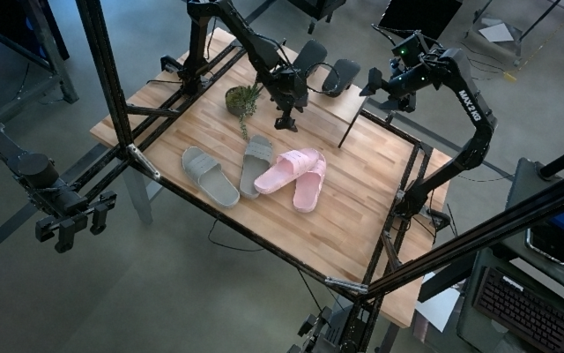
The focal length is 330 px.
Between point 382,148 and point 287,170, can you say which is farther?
point 382,148

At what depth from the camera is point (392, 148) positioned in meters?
1.394

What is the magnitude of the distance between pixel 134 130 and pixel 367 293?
916 mm

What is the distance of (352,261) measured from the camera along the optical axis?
1.099 meters

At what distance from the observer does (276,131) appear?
1.304 m

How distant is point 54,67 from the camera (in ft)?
6.294

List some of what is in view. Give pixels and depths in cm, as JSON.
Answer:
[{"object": "potted plant", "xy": [234, 103], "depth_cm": 124.0}, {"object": "pink slide", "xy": [303, 161], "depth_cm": 111.5}, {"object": "keyboard", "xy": [499, 306], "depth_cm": 105.7}, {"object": "grey slide", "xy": [228, 196], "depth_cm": 109.4}]

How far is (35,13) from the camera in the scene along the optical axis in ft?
5.316

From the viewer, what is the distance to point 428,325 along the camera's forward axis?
1796 millimetres

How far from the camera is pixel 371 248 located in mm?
1139

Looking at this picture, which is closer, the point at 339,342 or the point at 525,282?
the point at 339,342

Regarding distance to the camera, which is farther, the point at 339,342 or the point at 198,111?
the point at 198,111

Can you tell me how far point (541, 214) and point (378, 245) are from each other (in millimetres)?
668

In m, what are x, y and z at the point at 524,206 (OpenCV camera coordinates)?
(0.371, 0.045, 0.511)

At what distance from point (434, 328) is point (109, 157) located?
5.824 ft

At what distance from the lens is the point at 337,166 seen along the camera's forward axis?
4.213ft

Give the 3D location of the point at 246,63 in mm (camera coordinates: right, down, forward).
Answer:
(-156, -495, 1462)

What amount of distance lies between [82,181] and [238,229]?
495 millimetres
